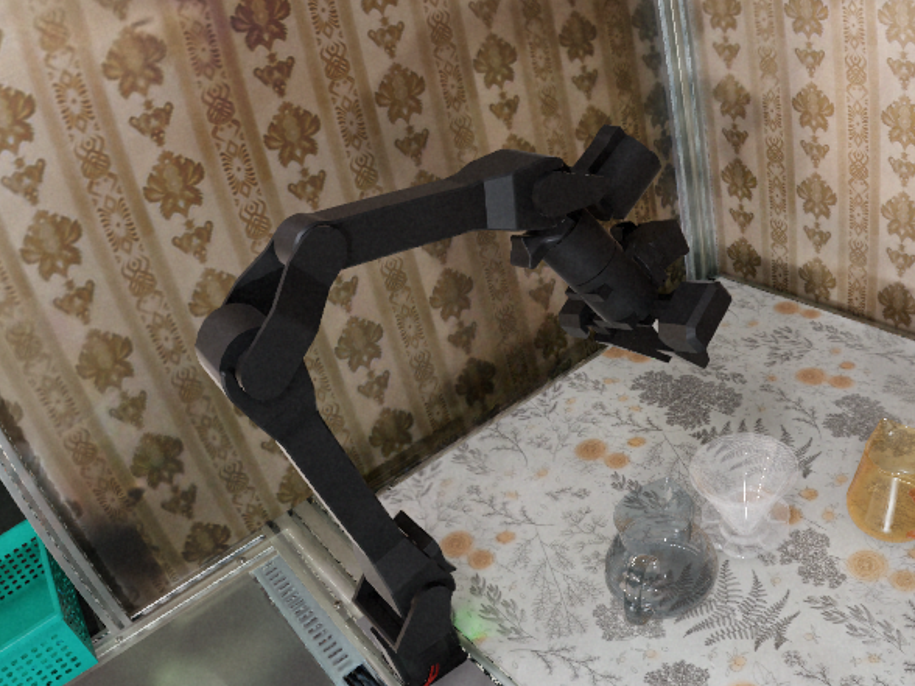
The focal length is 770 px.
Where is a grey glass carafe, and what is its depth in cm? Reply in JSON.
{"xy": [683, 571], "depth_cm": 66.5}
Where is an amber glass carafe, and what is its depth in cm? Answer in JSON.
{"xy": [901, 464], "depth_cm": 75.8}
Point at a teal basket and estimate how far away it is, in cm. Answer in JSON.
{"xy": [16, 651], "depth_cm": 65.1}
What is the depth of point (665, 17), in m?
1.047
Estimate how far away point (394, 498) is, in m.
0.901
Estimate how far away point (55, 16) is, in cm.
55.8
